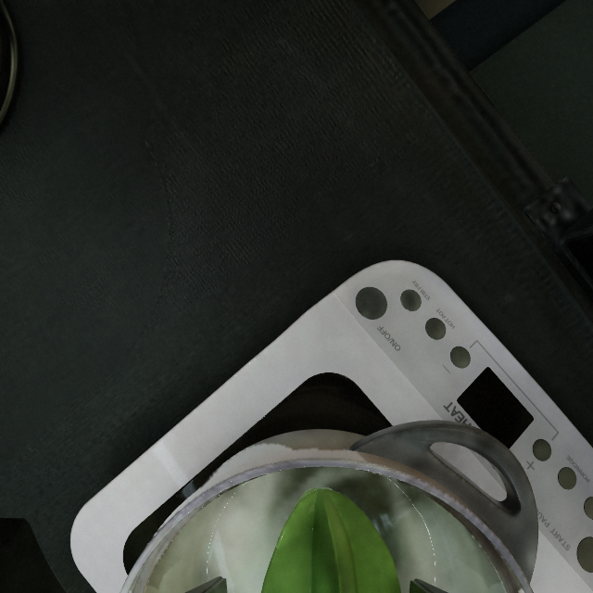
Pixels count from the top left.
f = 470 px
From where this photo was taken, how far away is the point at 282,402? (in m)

Depth: 0.180 metres.

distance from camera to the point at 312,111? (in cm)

Roughly 21.7 centimetres from the viewpoint.

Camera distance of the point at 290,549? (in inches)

It's about 5.8 inches away.

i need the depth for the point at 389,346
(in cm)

I'd estimate 18.0 centimetres.

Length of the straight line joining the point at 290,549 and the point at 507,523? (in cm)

They're about 6.4 centimetres apart.

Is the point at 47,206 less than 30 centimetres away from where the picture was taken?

Yes

